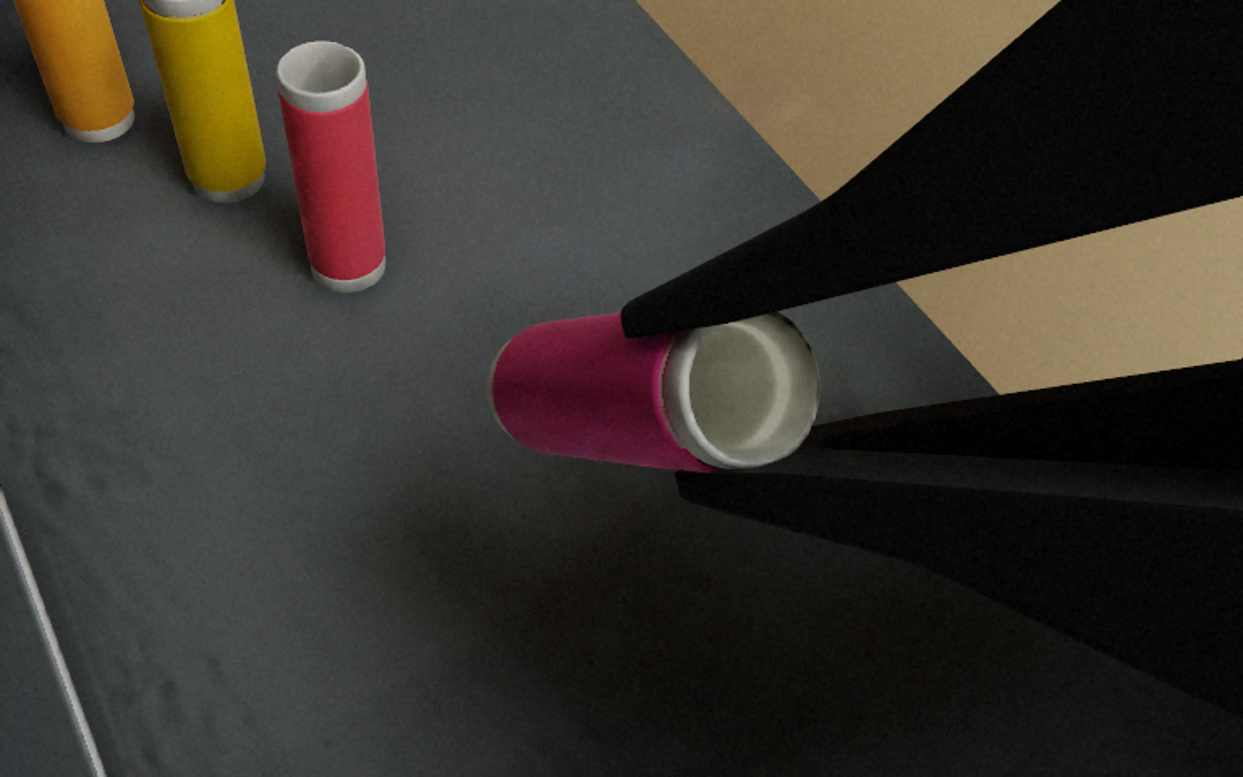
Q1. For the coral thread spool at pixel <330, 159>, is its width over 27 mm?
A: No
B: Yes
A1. A

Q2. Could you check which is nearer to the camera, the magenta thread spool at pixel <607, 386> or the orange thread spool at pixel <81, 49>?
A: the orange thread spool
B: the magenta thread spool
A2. B

